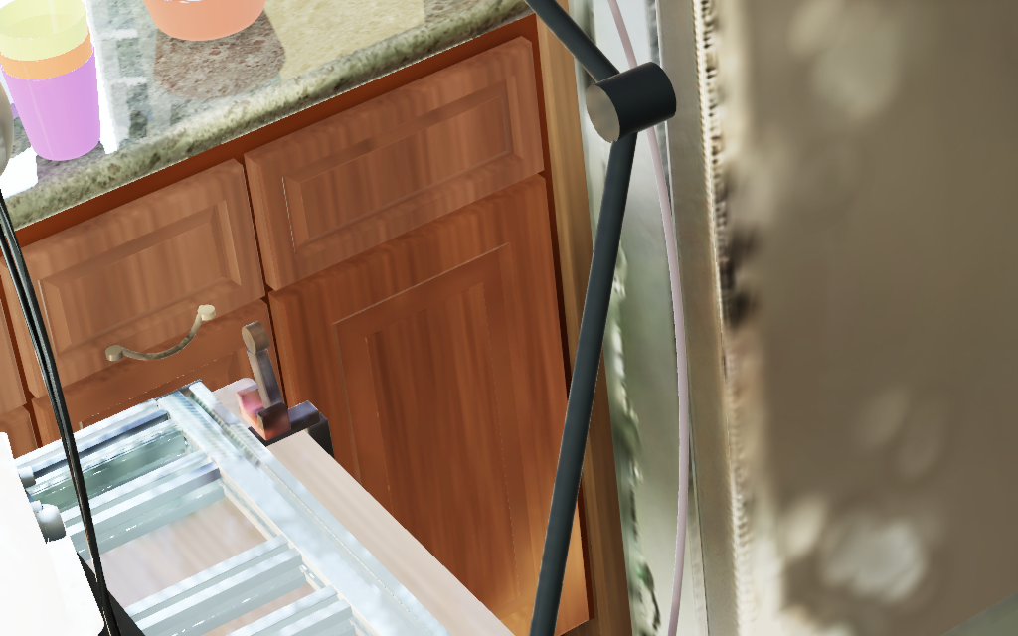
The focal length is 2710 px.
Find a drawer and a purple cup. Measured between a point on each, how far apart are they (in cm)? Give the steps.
Drawer: pixel (304, 190), depth ≈ 235.4 cm
Purple cup: pixel (61, 113), depth ≈ 217.1 cm
Offset in the image plane ≈ 18.9 cm
Depth offset = 235.4 − 217.1 = 18.3 cm
Distance = √(offset in the image plane² + depth offset²) = √(18.9² + 18.3²) = 26.3 cm
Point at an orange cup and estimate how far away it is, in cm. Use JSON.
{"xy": [23, 68], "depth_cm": 214.3}
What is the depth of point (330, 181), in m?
2.366
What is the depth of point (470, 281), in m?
2.522
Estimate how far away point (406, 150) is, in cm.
239.9
